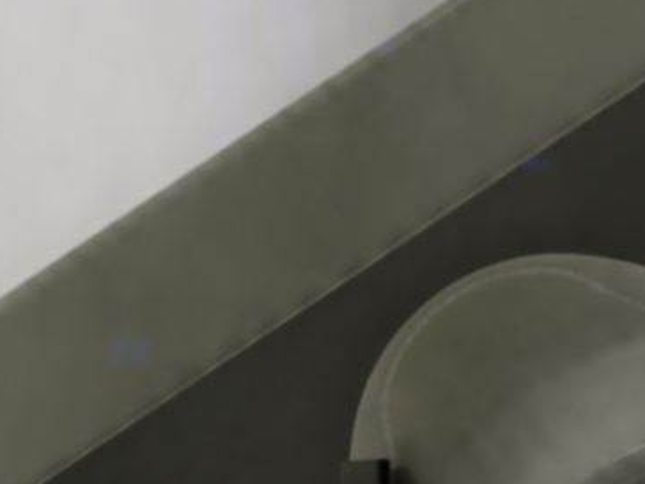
### Identify whichever of the spot at (482, 29) and the spot at (564, 215) lies farther from the camera.
The spot at (564, 215).

### What is the depth value of the spot at (147, 169)? (Unit: centimetres)
21.2 cm.

### What's the camera's distance to the spot at (417, 89)? (Unit: centimetres)
12.6 cm.

